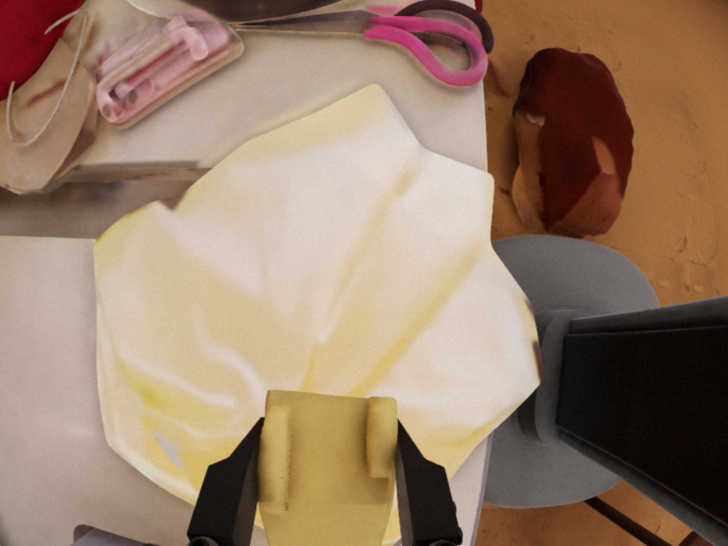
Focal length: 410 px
Going straight from the pink handled scissors @ (357, 24) to the small yellow fabric band @ (322, 488) covers 0.31m.
From the lens, the small yellow fabric band @ (322, 488) is about 0.13m away.
Seen from the camera, the pink handled scissors @ (357, 24) lie at a depth of 0.28m.
The depth at point (316, 468) is 0.13m.
Depth comparison of point (220, 514) and point (279, 237): the farther is point (279, 237).
Measured from the camera, point (87, 97) is 0.25m away.
Between point (333, 431) and point (544, 4), the one closer to the camera is point (333, 431).
Going straight from point (544, 4) to point (316, 468) covers 1.57m.
